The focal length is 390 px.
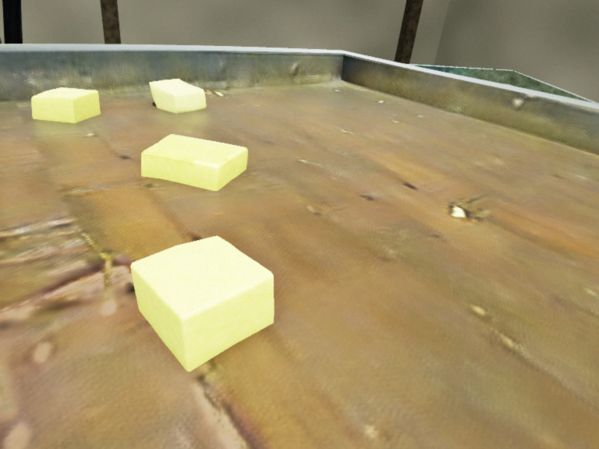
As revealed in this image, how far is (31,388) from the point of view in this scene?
10.8 centimetres

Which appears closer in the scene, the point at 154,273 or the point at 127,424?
the point at 127,424

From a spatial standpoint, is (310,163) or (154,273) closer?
(154,273)

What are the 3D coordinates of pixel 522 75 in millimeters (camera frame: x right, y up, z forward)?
(667, 448, 1176)

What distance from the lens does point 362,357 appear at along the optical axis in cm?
12.7

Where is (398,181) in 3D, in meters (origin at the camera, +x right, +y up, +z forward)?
(0.067, 0.029, 0.265)

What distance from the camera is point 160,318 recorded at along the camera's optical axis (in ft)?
0.397

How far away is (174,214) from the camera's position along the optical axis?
194 mm

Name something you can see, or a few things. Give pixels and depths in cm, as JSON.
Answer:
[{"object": "pale yellow block", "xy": [203, 286], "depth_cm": 11.9}]

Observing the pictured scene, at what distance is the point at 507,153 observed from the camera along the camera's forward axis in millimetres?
335

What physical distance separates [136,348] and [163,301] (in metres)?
0.022

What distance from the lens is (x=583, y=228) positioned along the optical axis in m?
0.229

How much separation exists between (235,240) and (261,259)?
19 millimetres

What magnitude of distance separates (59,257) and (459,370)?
155 millimetres

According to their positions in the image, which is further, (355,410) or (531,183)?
(531,183)

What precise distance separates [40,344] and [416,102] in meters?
0.438

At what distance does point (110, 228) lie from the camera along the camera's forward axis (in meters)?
0.178

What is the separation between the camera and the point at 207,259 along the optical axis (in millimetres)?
132
